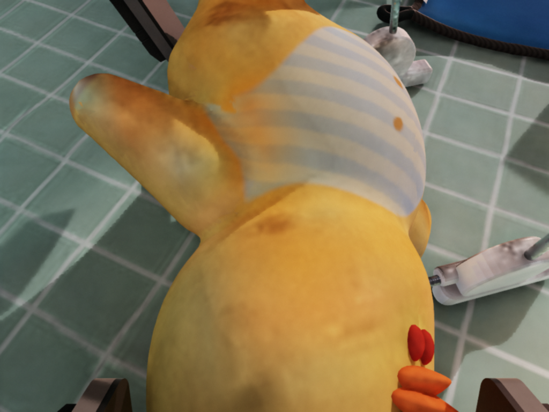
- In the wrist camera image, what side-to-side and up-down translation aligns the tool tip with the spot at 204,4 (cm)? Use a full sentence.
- To face the spot at 204,4 head-on, the hand should translate 3.4 cm to the left and 10.7 cm up.
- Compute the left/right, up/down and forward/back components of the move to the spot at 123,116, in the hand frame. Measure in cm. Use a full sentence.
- The hand-frame displacement from the fingertips to the spot at 123,116 is 5.3 cm to the left, 6.8 cm up and 3.6 cm forward.
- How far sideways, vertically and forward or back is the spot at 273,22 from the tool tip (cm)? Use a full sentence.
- In the end effector's own frame, reaching the spot at 273,22 takes a move of 0.8 cm to the left, 9.7 cm up and 5.2 cm forward.
